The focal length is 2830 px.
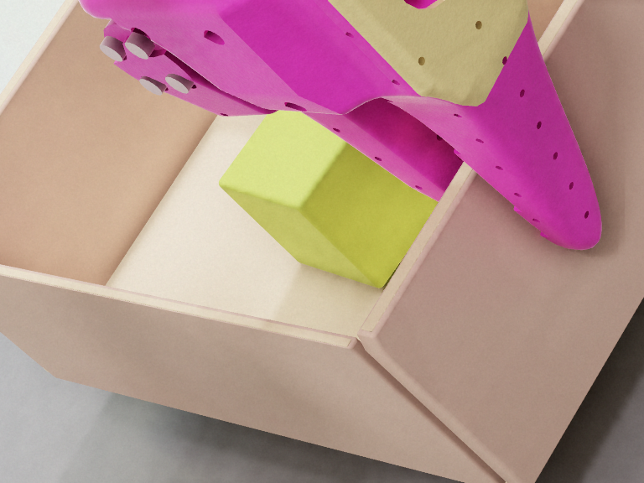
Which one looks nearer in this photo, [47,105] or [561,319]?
[561,319]

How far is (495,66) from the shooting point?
1.565 ft

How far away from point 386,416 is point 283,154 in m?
0.08

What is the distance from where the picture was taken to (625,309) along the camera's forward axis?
0.54 meters

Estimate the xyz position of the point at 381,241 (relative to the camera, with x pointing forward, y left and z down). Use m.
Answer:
(0.589, -0.012, 0.000)

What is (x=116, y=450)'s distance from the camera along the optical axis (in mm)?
655

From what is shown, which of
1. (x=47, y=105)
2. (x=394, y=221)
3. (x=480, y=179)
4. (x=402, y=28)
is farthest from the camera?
(x=47, y=105)

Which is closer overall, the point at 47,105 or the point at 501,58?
the point at 501,58

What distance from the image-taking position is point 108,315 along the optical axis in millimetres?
577

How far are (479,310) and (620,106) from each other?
0.163 ft

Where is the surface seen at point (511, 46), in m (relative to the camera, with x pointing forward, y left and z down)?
(0.479, -0.032, -0.033)

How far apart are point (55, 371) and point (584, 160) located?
179 millimetres

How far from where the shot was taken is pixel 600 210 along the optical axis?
532 millimetres

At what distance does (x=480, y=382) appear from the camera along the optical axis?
0.52 m

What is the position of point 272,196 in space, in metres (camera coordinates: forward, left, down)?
(0.584, 0.010, -0.009)

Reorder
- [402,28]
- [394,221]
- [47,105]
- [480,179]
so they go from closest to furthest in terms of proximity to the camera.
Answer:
[402,28]
[480,179]
[394,221]
[47,105]

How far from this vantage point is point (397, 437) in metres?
0.54

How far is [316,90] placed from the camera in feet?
1.55

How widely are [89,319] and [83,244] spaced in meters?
0.07

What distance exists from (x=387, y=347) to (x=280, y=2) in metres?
0.07

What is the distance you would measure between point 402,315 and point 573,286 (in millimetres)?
42

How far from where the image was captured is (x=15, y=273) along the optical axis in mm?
593

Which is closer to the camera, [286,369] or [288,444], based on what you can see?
[286,369]
